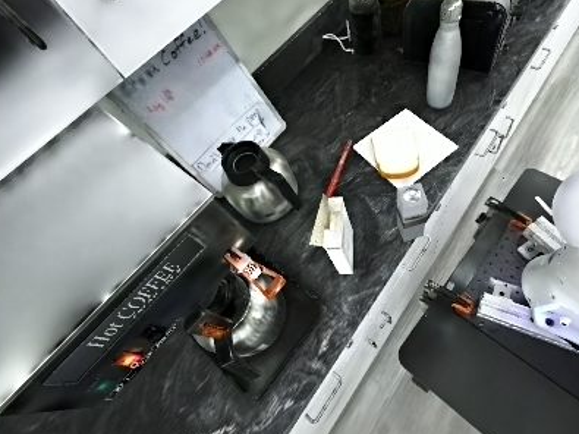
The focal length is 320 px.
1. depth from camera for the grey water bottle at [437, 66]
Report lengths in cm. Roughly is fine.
68 cm
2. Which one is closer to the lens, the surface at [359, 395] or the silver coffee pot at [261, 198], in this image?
The silver coffee pot at [261, 198]
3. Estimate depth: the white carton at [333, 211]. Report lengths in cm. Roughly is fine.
56 cm
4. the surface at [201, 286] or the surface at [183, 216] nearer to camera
The surface at [183, 216]
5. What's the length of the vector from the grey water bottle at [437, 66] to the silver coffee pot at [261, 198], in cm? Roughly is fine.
50 cm
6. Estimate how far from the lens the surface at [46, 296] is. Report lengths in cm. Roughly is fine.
29 cm
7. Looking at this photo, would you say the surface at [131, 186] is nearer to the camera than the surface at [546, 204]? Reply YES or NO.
YES
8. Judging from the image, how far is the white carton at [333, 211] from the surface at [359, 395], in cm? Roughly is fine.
108 cm
